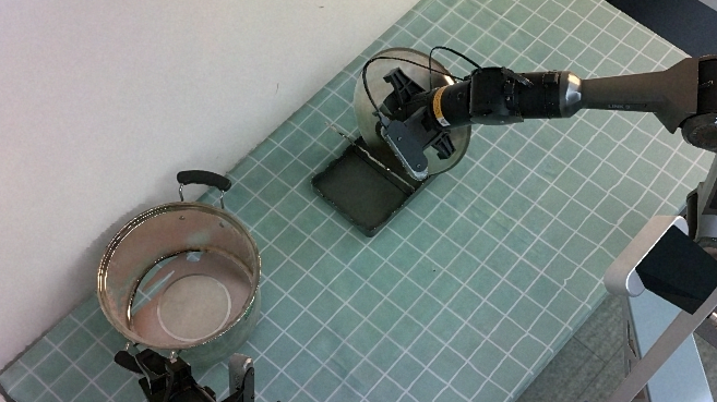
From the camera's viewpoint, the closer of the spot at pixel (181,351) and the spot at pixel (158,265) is the spot at pixel (181,351).
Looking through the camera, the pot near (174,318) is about 1.30 metres away.
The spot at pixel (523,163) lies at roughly 1.43 metres from the camera.
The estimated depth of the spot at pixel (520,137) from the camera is 1.46 metres.
